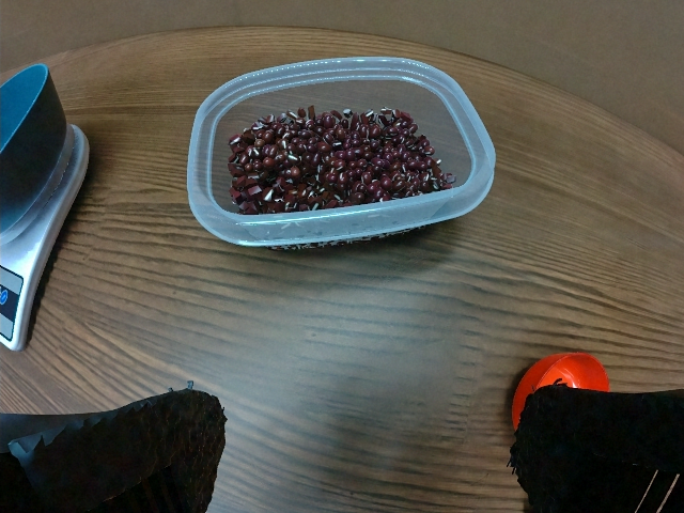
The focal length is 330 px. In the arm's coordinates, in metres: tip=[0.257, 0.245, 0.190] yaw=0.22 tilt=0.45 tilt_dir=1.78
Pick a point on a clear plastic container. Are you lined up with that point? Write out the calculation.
Clear plastic container: at (387, 82)
Going straight down, the gripper lands at: (354, 405)
Offset right in the image ≈ 0.022 m
Offset up in the image ≈ 0.190 m
Image right, in the arm's axes = (cos(yaw), sin(yaw)) = (cos(0.22), sin(0.22)) = (0.976, 0.218)
Image up, in the arm's axes = (-sin(yaw), cos(yaw)) = (-0.218, 0.976)
Move = offset right * image right + offset up * image up = 0.022 * (0.976, 0.218) + 0.190 * (-0.218, 0.976) = (-0.020, 0.190) m
Target = tip + move = (0.257, 0.245) + (-0.020, 0.190) = (0.237, 0.435) m
Length of the move = sqrt((-0.020)^2 + 0.190^2) = 0.191 m
Lined up (within 0.02 m)? 0.191 >= 0.02, so no
